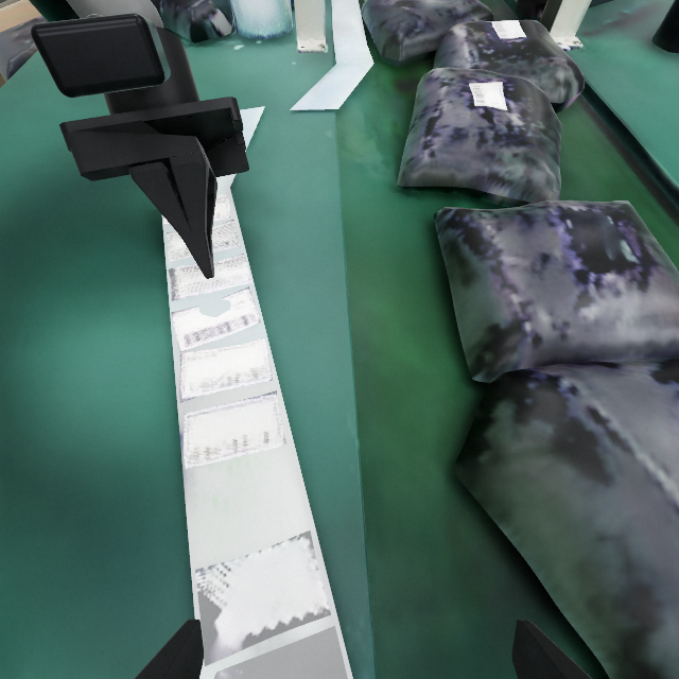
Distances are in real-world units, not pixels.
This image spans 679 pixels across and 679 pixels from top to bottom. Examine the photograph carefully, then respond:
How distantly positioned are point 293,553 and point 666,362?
0.240 meters

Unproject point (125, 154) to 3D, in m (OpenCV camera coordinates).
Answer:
(-0.126, -0.109, 0.208)

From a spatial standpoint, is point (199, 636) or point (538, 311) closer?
point (199, 636)

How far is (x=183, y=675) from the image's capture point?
0.082m

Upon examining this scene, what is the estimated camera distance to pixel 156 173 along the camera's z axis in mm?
212

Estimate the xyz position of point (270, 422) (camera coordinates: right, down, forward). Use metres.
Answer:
(-0.041, 0.049, 0.207)

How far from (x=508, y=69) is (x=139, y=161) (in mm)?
443

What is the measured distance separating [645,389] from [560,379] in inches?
1.59

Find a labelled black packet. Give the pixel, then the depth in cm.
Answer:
[465, 115], 34.8 cm

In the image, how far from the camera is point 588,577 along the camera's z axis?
0.530ft

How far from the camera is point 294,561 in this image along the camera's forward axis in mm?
171

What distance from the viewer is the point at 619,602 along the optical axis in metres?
0.155

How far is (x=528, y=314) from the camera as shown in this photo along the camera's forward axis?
0.748 feet

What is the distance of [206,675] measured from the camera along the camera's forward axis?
0.493ft

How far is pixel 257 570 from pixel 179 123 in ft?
0.847

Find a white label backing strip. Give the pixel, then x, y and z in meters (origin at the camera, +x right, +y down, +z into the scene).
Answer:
(257, 486), at (-0.044, 0.079, 0.190)

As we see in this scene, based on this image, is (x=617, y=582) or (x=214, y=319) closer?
(x=617, y=582)

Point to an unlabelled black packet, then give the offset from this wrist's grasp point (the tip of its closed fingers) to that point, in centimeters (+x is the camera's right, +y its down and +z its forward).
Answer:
[511, 300], offset (11.1, -10.5, 14.3)

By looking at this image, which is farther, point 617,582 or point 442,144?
point 442,144

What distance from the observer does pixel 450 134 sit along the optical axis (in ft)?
1.107
